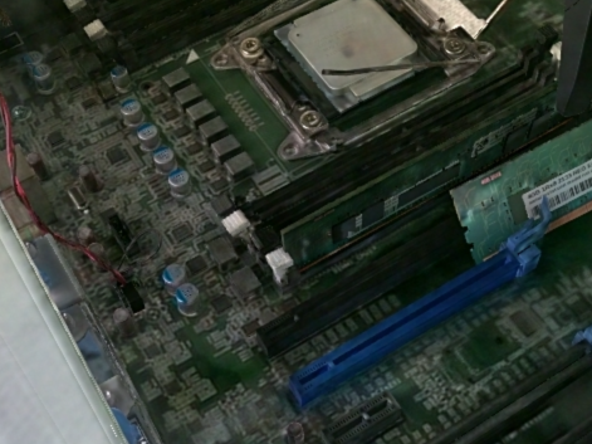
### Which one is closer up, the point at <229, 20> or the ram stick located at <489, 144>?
The ram stick located at <489, 144>.

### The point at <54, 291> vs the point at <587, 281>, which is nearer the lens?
The point at <54, 291>.

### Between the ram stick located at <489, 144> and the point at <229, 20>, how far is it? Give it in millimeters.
130 mm.

